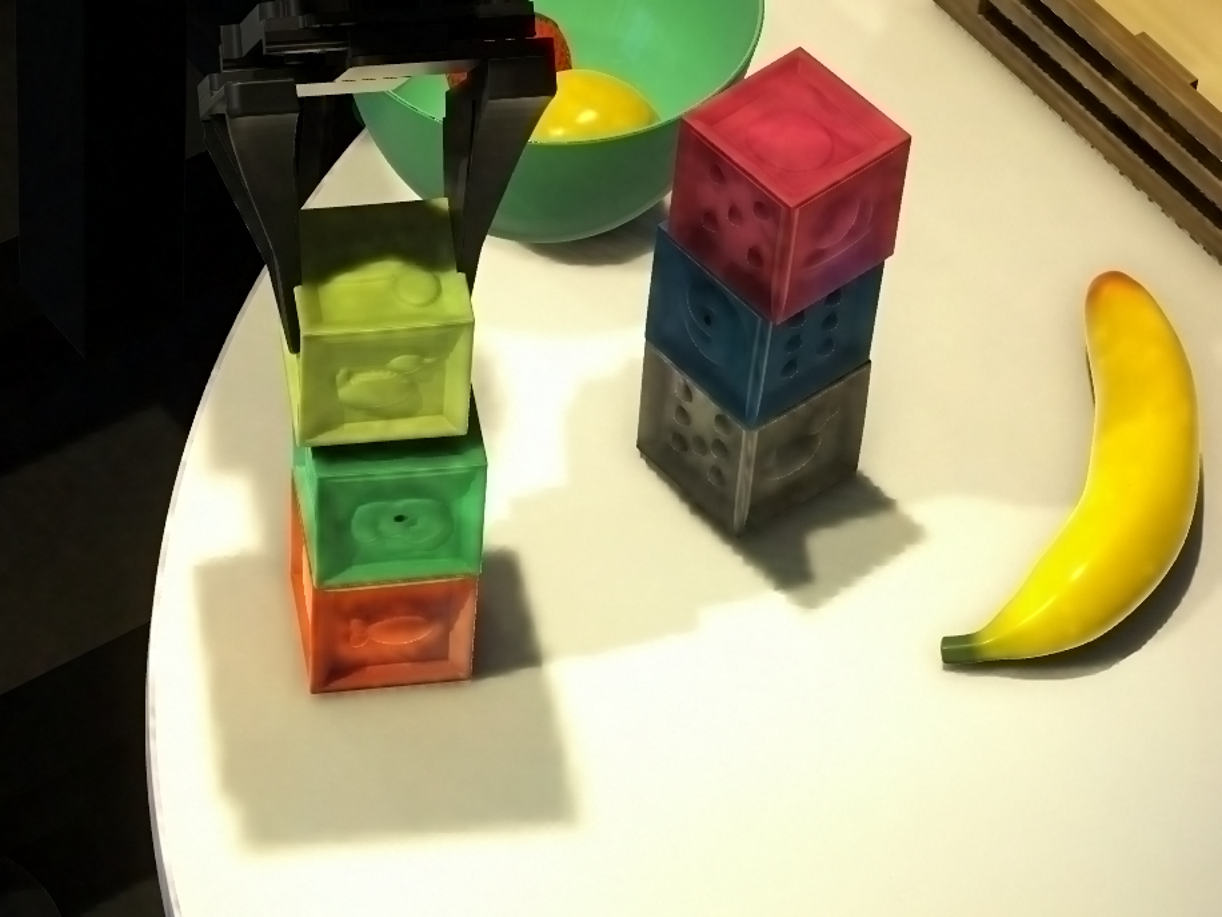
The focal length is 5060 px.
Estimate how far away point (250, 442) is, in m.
1.726
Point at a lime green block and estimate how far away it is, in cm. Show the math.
Position in the image: (372, 266)
Opposite edges: (366, 204), (385, 440)
Size in the image = √((385 - 366)² + (440 - 204)²) = 237 px
True size ≈ 7.3 cm
Depth = focal length · true size / size in the image = 5060 · 7.3 / 237 = 155.9 cm
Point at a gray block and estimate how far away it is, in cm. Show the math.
Position in the image: (685, 447)
Opposite edges: (637, 434), (858, 454)
Size in the image = √((858 - 637)² + (454 - 434)²) = 222 px
True size ≈ 7.6 cm
Depth = focal length · true size / size in the image = 5060 · 7.6 / 222 = 173.2 cm
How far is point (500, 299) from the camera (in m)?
1.778
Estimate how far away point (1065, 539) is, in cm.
167.5
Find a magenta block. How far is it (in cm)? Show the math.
Position in the image: (809, 178)
Opposite edges: (713, 272), (862, 96)
Size in the image = √((862 - 713)² + (272 - 96)²) = 231 px
True size ≈ 7.5 cm
Depth = focal length · true size / size in the image = 5060 · 7.5 / 231 = 164.3 cm
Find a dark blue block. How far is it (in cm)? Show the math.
Position in the image: (781, 362)
Opposite edges: (647, 312), (869, 355)
Size in the image = √((869 - 647)² + (355 - 312)²) = 226 px
True size ≈ 7.6 cm
Depth = focal length · true size / size in the image = 5060 · 7.6 / 226 = 170.2 cm
